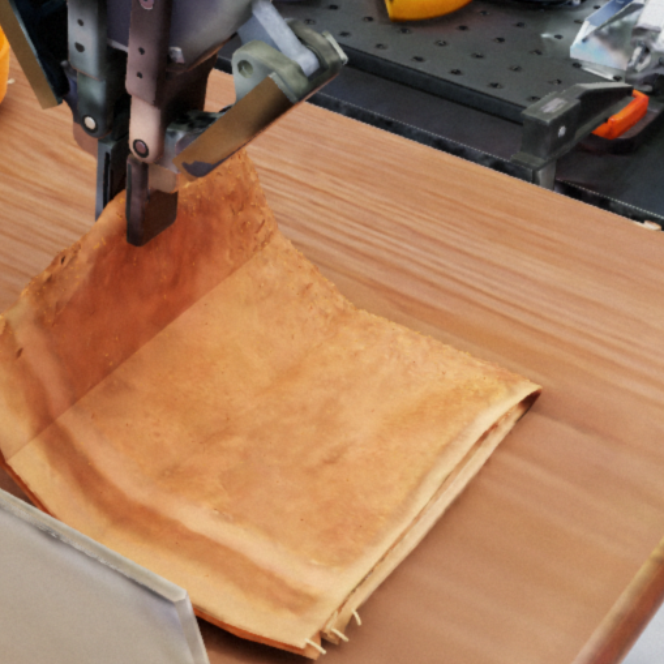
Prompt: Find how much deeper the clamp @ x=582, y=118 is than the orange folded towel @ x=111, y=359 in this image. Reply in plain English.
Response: Behind the orange folded towel @ x=111, y=359, at a greater camera distance, sits the clamp @ x=582, y=118, by 253 mm.

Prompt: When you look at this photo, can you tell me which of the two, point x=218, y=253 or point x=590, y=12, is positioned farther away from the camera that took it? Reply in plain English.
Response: Depth comparison of point x=218, y=253 and point x=590, y=12: the farther is point x=590, y=12.

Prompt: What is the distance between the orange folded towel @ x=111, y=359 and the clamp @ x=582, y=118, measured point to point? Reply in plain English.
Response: Measured point to point, the orange folded towel @ x=111, y=359 and the clamp @ x=582, y=118 are 348 mm apart.

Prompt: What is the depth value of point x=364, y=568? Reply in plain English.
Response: The depth of point x=364, y=568 is 503 mm.

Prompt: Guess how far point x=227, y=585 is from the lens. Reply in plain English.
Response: Seen from the camera, point x=227, y=585 lies at a depth of 493 mm.

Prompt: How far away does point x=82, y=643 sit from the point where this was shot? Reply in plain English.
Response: From the viewpoint of this photo, point x=82, y=643 is 334 mm away.

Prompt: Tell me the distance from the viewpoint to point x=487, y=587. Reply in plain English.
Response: From the viewpoint of this photo, point x=487, y=587 is 507 mm away.

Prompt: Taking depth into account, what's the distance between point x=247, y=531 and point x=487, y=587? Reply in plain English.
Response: A straight line from point x=247, y=531 to point x=487, y=587 would be 82 mm long.

